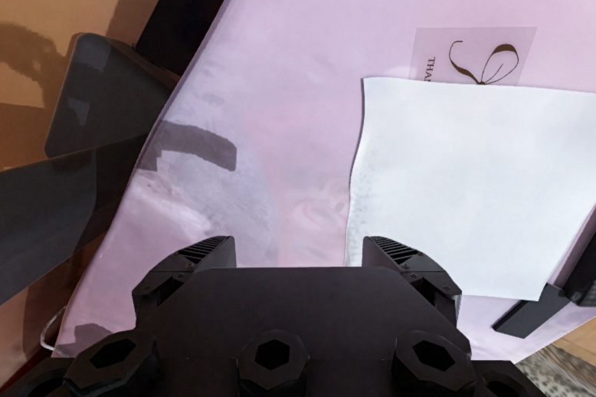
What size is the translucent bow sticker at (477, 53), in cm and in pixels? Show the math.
True size: about 12.9 cm
Edges: (412, 51), (526, 56)
Size in the image = sqrt((526 - 412)^2 + (56 - 51)^2) = 114 px
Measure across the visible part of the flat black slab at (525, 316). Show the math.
True size: about 12.9 cm
Edges: (504, 334), (561, 289)
Size in the image = sqrt((561 - 504)^2 + (334 - 289)^2) = 73 px
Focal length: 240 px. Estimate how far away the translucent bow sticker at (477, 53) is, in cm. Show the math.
Depth = focal length * true size / size in the image = 240 * 12.9 / 114 = 27.2 cm
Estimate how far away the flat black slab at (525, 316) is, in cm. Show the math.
Depth = focal length * true size / size in the image = 240 * 12.9 / 73 = 42.4 cm
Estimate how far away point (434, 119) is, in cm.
29.3
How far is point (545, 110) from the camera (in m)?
0.290
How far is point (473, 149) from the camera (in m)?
0.310
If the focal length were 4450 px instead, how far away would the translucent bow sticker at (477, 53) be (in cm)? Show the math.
Depth = focal length * true size / size in the image = 4450 * 12.9 / 114 = 503.6 cm
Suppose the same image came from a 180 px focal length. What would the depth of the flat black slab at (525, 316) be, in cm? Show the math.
Depth = focal length * true size / size in the image = 180 * 12.9 / 73 = 31.8 cm
